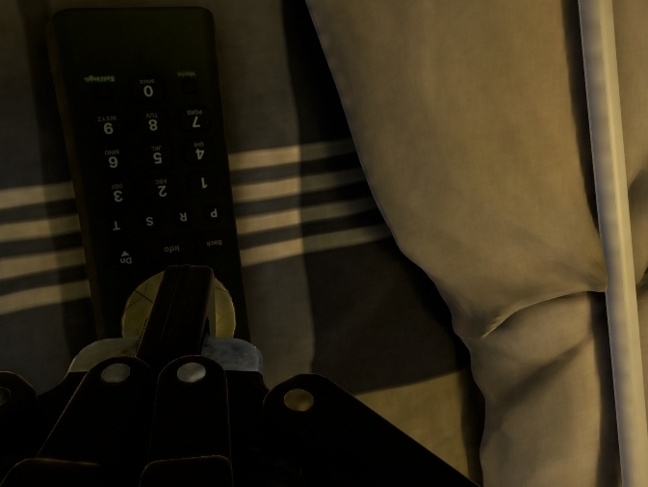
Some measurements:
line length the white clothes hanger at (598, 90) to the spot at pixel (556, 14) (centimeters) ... 2
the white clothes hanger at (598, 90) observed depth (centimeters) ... 14
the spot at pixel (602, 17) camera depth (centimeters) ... 14
